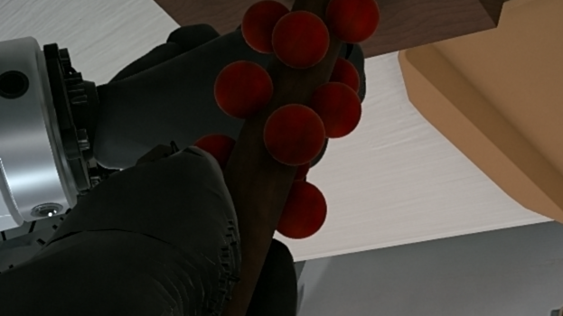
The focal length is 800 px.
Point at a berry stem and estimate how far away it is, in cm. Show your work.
Position in the image: (283, 149)
Opposite edges: (215, 97), (333, 139)
Apparent size = √((333 − 215)² + (139 − 97)²) = 125 px
Physical size ≈ 1.9 cm
Depth = focal length × physical size / apparent size = 800 × 1.9 / 125 = 12.2 cm
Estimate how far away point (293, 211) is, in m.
0.116
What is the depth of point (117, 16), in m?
0.737
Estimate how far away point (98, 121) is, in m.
0.346
